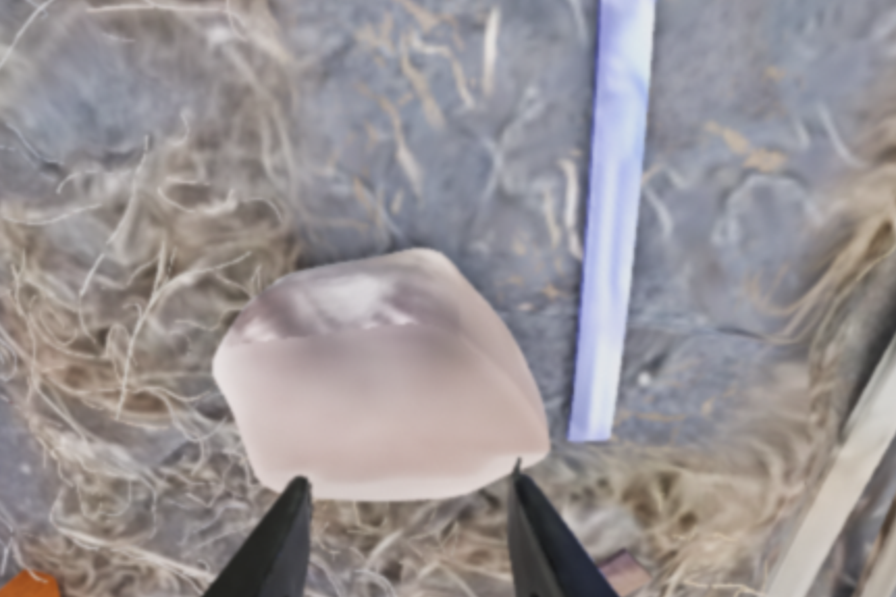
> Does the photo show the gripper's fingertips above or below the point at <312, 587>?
Above
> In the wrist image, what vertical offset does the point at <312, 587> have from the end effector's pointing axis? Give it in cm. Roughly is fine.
25 centimeters down
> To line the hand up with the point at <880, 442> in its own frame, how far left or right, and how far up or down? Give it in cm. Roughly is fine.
29 centimeters right, 12 centimeters down
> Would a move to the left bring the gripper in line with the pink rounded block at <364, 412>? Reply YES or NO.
YES
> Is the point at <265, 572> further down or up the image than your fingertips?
Down
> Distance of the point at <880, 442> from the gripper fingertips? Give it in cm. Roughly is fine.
34 centimeters
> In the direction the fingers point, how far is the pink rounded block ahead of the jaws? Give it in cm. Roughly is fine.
8 centimeters
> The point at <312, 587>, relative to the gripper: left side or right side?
Left
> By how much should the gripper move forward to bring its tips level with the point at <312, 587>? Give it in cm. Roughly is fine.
11 centimeters
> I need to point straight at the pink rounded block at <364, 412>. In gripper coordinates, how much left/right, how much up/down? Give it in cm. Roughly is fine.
2 centimeters left, 6 centimeters down
